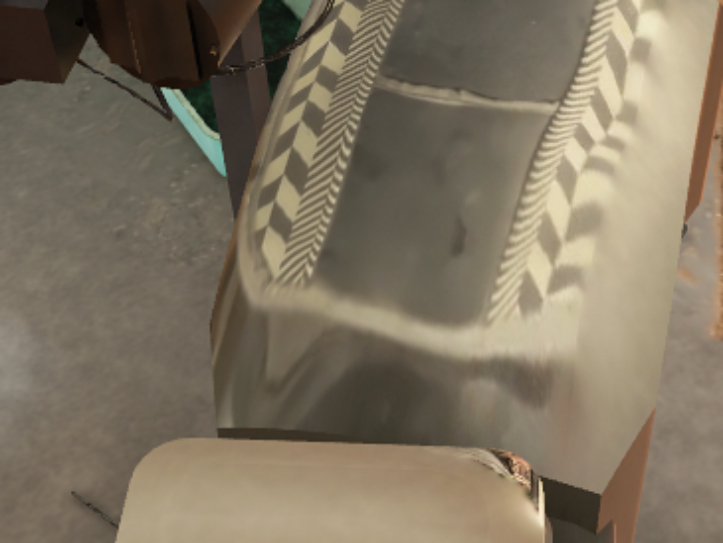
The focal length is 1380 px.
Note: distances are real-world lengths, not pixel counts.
The vector from the spot at pixel x=389, y=106 to the spot at pixel x=601, y=320 has a length of 17.6 centimetres.
Looking through the camera, the spot at pixel x=567, y=50 is about 80.4 centimetres away.
Between the spot at pixel x=10, y=270 and the spot at pixel x=607, y=175, the one that comes first in depth is the spot at pixel x=607, y=175.
Of the spot at pixel x=171, y=220 and the spot at pixel x=601, y=320, the more distant from the viewpoint is the spot at pixel x=171, y=220.
The range from the camera to the spot at pixel x=712, y=115 is 97.1 centimetres.
A string stretched from the spot at pixel x=10, y=270 to the spot at pixel x=712, y=115 would measure 137.5 centimetres.
The estimated depth of the spot at pixel x=389, y=106 from the camera is 78.4 centimetres.
The 3D distance between the spot at pixel x=607, y=175 and the spot at pixel x=567, y=50 comes to 9.2 centimetres.
